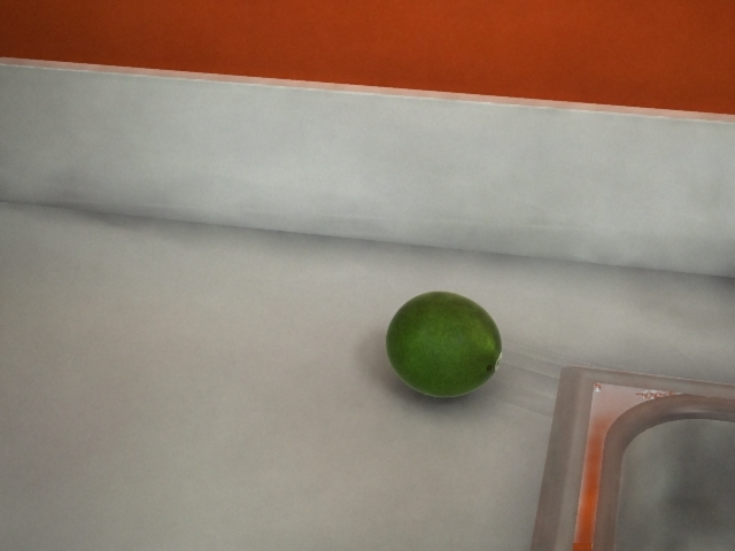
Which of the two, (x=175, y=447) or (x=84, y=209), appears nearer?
(x=175, y=447)

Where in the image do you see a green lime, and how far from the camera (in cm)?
[447, 330], 64.8 cm

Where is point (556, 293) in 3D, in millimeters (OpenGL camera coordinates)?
(117, -11, -778)

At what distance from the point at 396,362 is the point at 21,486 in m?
0.200

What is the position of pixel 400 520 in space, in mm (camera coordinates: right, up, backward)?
(15, -116, -594)

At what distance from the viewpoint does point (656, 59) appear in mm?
751

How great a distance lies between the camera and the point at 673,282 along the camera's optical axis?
31.03 inches

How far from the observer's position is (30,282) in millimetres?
792

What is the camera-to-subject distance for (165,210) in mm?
865

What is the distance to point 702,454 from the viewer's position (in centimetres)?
68.7

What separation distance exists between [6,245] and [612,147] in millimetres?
401

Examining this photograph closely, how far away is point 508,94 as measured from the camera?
30.82 inches

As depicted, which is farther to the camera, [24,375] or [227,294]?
[227,294]

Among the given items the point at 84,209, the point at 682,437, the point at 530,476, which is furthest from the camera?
the point at 84,209

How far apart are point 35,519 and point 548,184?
0.377m

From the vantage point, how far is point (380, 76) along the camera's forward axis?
2.612 ft

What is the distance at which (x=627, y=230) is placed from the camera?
2.606ft

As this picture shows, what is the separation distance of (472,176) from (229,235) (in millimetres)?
171
